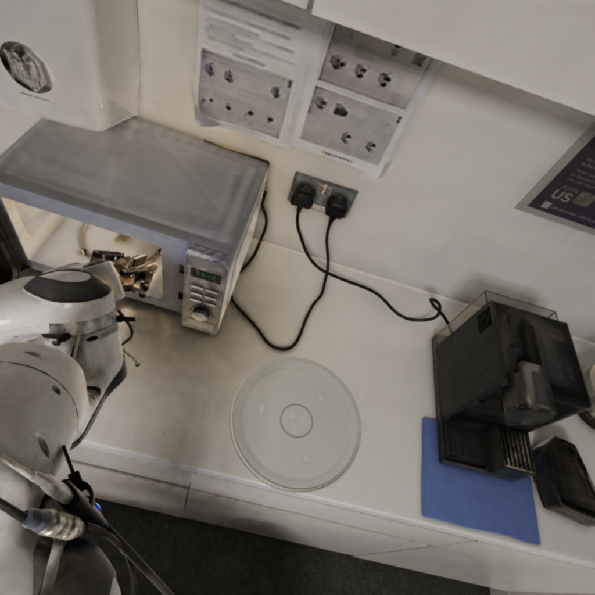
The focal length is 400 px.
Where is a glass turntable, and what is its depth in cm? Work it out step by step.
Location: (304, 432)
Opposite edges: (295, 357), (295, 493)
Span in pixels = 493 − 357 = 136 px
Real span ≈ 26.7 cm
Distance from the camera = focal length × real span / span in pixels = 400 × 26.7 / 136 = 78.5 cm
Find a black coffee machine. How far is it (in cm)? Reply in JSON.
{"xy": [522, 382], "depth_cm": 70.8}
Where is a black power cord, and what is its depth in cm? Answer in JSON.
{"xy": [326, 278], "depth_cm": 103.0}
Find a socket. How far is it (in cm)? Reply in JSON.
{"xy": [343, 191], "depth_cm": 89.8}
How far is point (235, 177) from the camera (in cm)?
80.6
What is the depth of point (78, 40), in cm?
61.0
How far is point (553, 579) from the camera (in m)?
1.07
